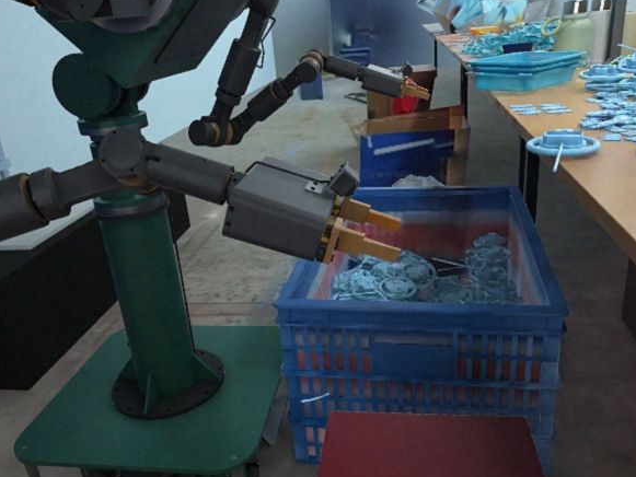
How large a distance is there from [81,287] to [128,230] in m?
1.07

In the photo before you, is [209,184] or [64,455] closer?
[209,184]

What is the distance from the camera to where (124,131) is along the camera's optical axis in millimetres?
559

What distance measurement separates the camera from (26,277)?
66.87 inches

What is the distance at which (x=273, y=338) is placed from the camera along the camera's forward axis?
139.3cm

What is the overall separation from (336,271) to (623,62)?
95.6cm

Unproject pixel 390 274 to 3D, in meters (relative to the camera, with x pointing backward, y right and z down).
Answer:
(-1.625, 0.211, 0.104)

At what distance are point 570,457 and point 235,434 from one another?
77.7 cm

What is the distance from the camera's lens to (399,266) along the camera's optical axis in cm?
162.5

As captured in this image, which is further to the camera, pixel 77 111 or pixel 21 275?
pixel 21 275

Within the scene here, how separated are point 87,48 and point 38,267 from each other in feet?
3.72

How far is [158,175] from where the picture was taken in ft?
1.79

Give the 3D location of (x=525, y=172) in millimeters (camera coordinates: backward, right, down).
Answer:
(-2004, 748, -238)

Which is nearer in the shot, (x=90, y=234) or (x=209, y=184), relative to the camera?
(x=209, y=184)

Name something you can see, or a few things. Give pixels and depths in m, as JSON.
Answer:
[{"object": "blue basket", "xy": [497, 76], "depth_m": 1.466}, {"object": "blue wheel housing", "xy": [556, 144], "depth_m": 0.848}]

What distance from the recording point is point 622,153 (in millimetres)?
827

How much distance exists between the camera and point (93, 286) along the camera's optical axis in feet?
6.75

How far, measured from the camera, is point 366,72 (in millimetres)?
1281
